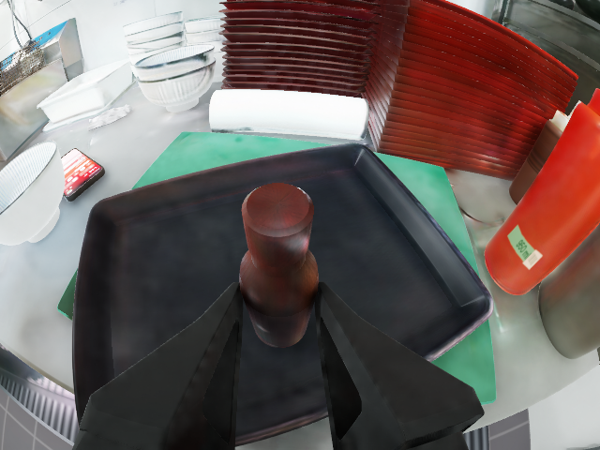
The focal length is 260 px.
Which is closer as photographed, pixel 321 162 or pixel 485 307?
pixel 485 307

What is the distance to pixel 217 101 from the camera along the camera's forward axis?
322 millimetres

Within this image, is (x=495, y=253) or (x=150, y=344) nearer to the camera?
(x=150, y=344)

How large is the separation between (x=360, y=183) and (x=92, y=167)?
1.261ft

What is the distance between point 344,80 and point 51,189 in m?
0.428

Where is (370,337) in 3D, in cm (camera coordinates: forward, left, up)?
(6.1, -1.8, -2.9)

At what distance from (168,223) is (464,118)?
1.219 feet

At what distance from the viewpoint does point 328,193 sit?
25.9 centimetres

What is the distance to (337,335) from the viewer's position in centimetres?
7.0

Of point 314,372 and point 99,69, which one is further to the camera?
point 99,69

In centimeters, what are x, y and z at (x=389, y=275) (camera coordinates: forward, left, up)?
(19.9, -7.3, -4.1)

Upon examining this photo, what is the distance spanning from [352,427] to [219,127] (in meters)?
0.373

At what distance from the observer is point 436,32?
197 millimetres

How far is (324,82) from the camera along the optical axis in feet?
1.158

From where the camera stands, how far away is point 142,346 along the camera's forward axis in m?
0.147

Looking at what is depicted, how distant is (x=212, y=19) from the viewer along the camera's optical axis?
1.285 ft

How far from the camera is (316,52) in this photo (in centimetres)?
32.6
